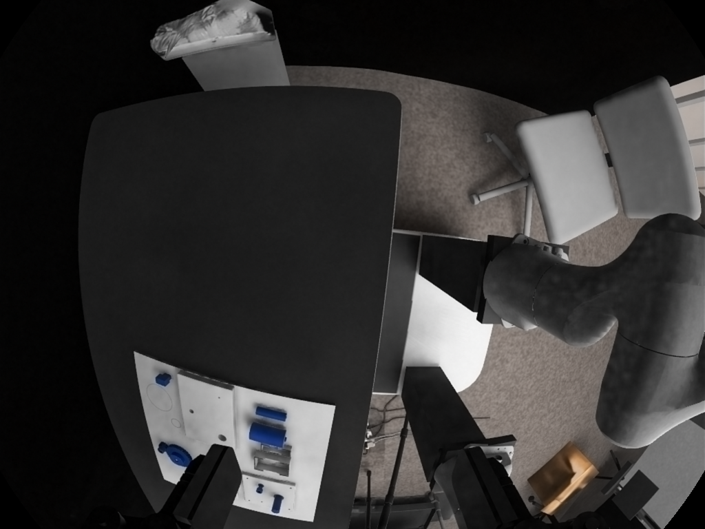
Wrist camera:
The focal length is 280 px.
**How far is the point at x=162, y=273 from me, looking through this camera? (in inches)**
15.0 in

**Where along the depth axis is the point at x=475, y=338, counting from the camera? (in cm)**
101.0 cm

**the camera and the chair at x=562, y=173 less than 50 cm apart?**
No

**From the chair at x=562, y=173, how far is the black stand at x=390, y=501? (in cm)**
127.8 cm

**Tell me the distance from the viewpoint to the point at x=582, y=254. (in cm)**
127.7 cm

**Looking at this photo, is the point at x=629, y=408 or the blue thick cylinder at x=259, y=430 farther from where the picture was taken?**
The blue thick cylinder at x=259, y=430

